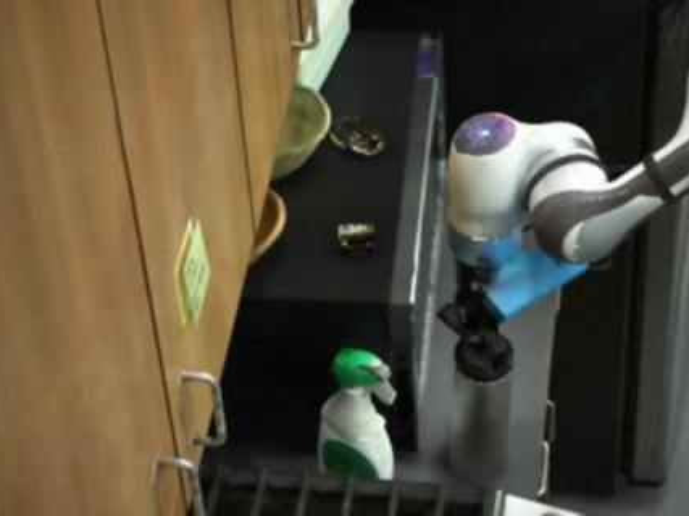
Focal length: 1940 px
Q: Could you estimate how far the silver thermos bottle near x=481, y=399 is from the camera?
A. 120 cm B. 247 cm C. 507 cm D. 59 cm
A: B.
Q: Which lies at a shorter distance from the camera: point x=236, y=426 or the cabinet door near x=183, y=63?
A. the cabinet door near x=183, y=63 B. point x=236, y=426
A: A.
Q: Please report the distance between the lens and the white spray bottle near x=349, y=450.
A. 1082 cm B. 519 cm C. 249 cm D. 2256 cm
A: C.
Q: Depth-wise, how much farther is the stove grate near x=455, y=499 than point x=196, y=455?
A. 50 cm B. 79 cm
A: A.
